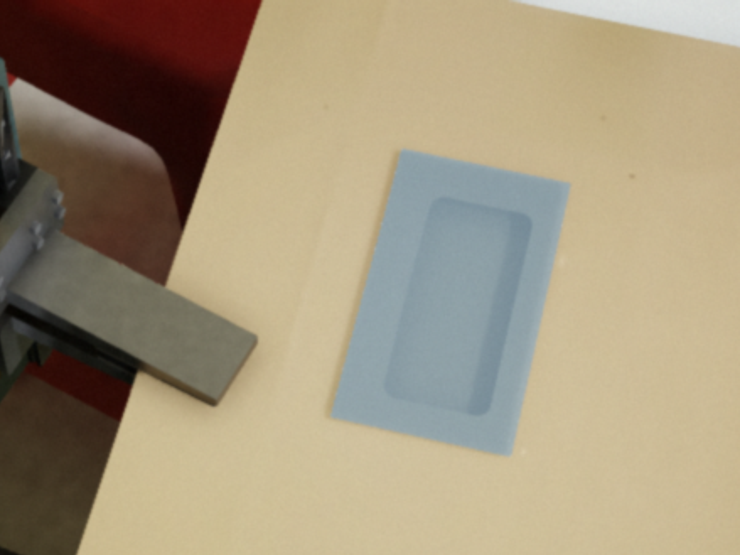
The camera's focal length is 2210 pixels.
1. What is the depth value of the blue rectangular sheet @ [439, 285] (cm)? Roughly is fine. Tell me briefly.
Around 65 centimetres.
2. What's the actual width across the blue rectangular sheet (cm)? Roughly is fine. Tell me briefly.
Around 5 centimetres, I'd say.
